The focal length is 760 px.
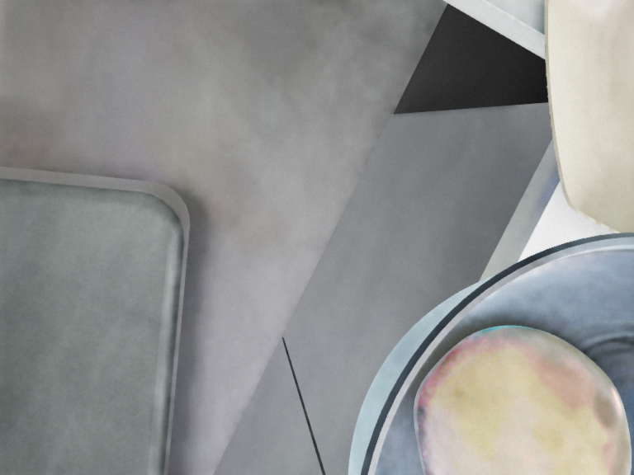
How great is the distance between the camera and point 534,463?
0.271 metres

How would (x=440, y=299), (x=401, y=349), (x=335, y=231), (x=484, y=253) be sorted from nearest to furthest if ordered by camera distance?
1. (x=401, y=349)
2. (x=484, y=253)
3. (x=440, y=299)
4. (x=335, y=231)

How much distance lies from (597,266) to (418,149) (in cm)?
64.1

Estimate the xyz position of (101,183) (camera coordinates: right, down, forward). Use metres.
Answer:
(-0.280, -0.070, 0.986)

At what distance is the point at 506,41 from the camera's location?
32.27 inches

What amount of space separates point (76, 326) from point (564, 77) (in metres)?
0.715

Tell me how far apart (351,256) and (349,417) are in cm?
30.1

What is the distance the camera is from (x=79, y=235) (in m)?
0.918

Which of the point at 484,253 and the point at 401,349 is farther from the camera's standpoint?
the point at 484,253

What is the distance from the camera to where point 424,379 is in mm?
281

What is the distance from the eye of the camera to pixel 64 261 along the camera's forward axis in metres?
0.920

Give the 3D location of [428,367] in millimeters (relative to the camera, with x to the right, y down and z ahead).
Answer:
(43, 50, 292)

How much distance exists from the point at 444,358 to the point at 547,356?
0.126 feet

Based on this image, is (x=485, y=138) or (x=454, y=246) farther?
(x=485, y=138)

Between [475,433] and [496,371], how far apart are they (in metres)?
0.024

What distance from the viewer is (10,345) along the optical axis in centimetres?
92.7

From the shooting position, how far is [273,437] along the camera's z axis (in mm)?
914

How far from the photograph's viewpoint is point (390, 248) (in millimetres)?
809

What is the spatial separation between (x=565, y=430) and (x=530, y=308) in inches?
1.89

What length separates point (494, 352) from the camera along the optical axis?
278 millimetres

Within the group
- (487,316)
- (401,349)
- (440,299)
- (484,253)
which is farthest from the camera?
(440,299)

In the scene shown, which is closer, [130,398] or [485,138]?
[485,138]

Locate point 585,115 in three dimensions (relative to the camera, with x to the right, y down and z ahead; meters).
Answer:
(0.144, -0.065, 0.406)
